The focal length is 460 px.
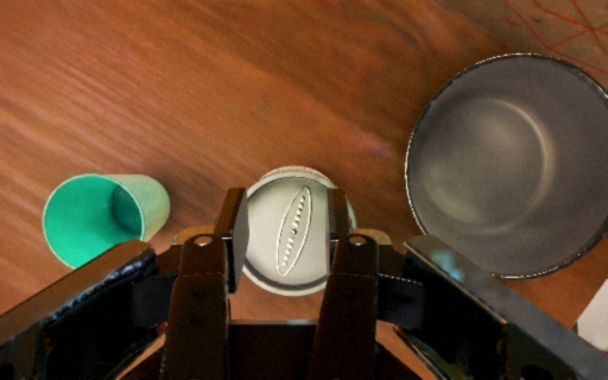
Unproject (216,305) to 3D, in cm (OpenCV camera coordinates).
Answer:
(-1.8, 2.4, 9.7)

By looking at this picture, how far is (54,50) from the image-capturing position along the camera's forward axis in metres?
0.278

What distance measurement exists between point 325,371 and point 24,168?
0.902 feet

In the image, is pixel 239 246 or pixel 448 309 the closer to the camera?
pixel 448 309

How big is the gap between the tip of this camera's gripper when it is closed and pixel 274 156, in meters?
0.116

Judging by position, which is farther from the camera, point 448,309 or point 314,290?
point 314,290

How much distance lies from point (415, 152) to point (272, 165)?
0.291 feet

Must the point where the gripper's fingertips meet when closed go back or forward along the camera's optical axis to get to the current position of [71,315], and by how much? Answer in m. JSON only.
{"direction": "back", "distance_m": 0.071}

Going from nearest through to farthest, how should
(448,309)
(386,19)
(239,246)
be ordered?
(448,309), (239,246), (386,19)

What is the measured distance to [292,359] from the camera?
0.092 m

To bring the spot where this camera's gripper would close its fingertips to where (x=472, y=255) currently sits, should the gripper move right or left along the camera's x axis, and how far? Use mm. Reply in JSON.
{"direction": "right", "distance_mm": 103}

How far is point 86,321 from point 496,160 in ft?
0.829

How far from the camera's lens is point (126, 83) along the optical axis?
0.281 m

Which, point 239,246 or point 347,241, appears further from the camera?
point 239,246

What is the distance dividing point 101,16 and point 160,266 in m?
0.212

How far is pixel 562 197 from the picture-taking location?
279mm

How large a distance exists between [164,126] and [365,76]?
127 millimetres

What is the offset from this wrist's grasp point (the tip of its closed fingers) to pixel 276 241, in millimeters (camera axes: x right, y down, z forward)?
(-8, 19, 67)

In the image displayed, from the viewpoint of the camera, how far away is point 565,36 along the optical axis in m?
0.296

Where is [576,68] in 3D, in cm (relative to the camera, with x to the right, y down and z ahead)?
(13.9, -6.2, 23.5)

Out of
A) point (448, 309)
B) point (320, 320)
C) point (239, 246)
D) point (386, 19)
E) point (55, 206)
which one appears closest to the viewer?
point (320, 320)

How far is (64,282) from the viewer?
0.364 feet

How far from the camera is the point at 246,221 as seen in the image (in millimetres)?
170

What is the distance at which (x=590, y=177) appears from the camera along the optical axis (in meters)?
0.263

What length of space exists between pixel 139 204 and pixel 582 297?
280 millimetres

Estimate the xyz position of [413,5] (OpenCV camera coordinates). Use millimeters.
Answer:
(66, -112, 279)

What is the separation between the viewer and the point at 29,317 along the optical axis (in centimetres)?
9.9
